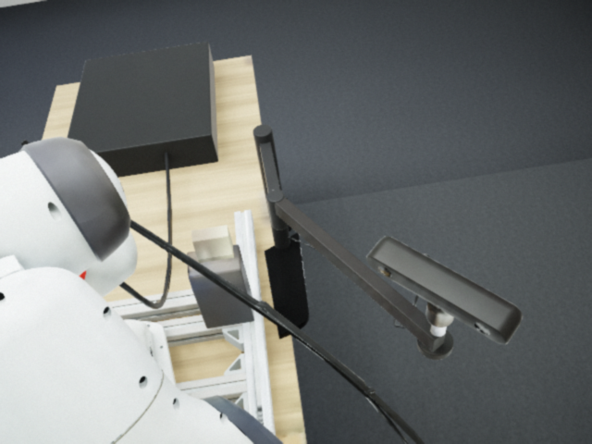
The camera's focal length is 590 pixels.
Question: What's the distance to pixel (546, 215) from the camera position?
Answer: 2.24 m.

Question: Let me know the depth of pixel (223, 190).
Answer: 1.39 m.

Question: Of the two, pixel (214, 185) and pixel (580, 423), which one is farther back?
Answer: Pixel (580, 423).

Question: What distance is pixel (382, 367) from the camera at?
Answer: 1.87 m.

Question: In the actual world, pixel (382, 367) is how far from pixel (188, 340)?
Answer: 0.94 m.

